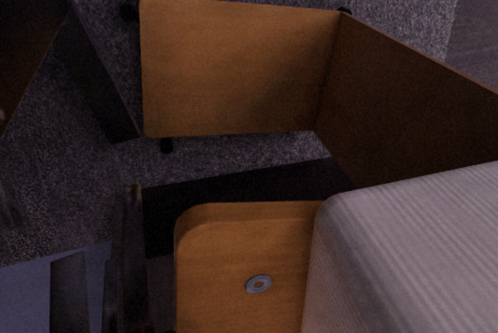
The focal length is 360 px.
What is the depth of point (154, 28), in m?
0.718
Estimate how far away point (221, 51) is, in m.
0.788
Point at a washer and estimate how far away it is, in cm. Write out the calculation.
Pixel: (249, 282)
Edge pixels: (244, 288), (271, 279)
Size in the image = sqrt((271 - 244)^2 + (288 - 279)^2) = 28 px
Real size: about 2.0 cm
Depth = focal length * real size / size in the image = 360 * 2.0 / 28 = 25.7 cm
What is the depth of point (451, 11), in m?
0.953
